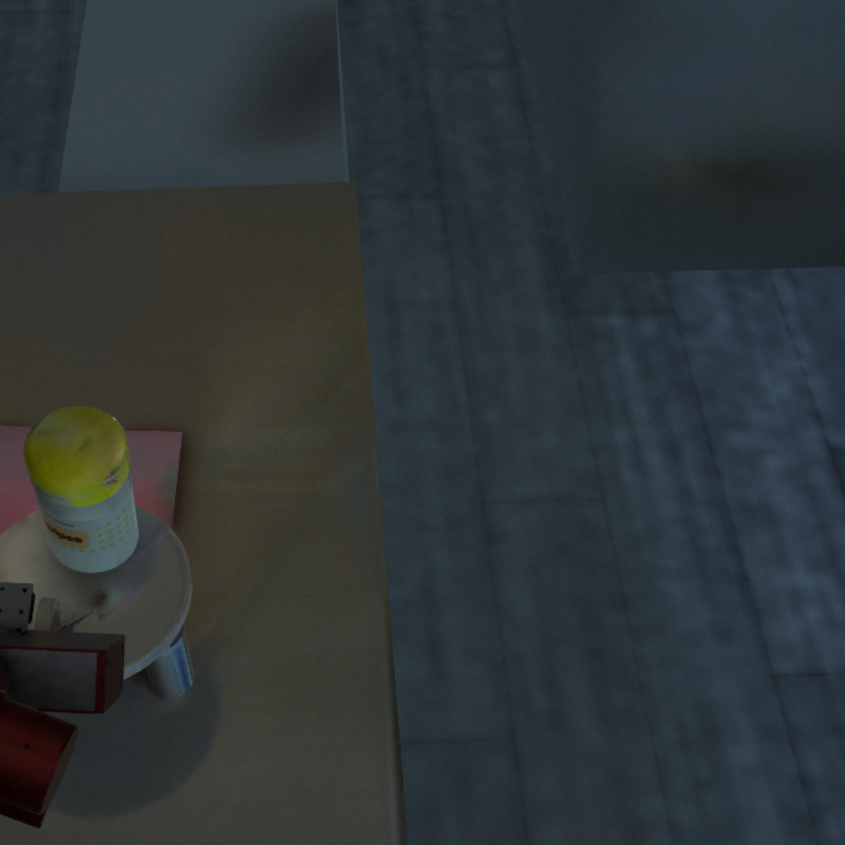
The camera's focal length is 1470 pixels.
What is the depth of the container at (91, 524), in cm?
120.1
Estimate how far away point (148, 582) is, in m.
1.219
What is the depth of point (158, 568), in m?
1.228
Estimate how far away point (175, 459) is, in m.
1.488
